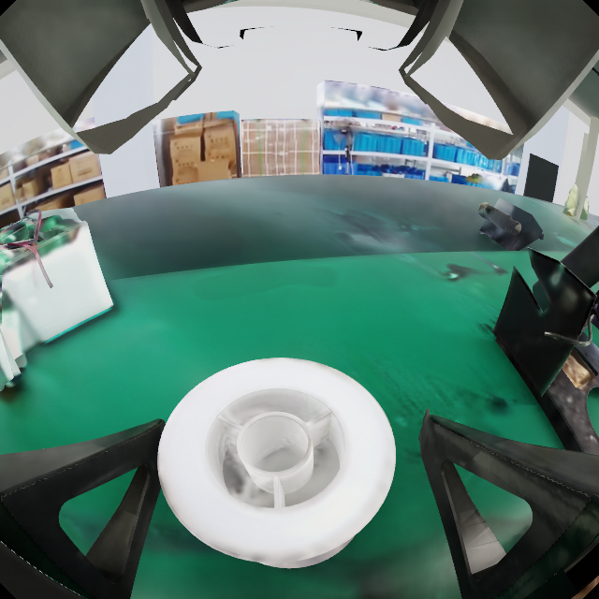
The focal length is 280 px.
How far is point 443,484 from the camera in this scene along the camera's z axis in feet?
0.223

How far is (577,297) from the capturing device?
3.96 inches

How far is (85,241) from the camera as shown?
18.4cm

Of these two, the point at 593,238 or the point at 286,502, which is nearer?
the point at 286,502

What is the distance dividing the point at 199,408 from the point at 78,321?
19.9 centimetres

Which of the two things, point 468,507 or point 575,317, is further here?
point 575,317

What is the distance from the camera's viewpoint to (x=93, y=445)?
0.052 meters

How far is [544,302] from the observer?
19.1 cm

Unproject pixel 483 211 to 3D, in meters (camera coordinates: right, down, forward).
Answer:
(0.317, -0.152, 0.402)

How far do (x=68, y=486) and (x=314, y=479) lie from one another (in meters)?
0.068

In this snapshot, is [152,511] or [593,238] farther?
[593,238]

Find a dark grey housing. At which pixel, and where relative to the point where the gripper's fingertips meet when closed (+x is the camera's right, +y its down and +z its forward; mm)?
[515, 232], offset (341, -154, 259)

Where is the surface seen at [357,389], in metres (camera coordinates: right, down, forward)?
(0.018, 0.028, 0.084)

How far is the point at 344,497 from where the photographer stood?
56mm

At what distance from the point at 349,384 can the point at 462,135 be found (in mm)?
82

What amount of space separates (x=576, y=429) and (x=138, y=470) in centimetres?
21.9

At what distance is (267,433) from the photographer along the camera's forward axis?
82 mm

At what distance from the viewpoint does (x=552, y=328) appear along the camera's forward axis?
0.121m
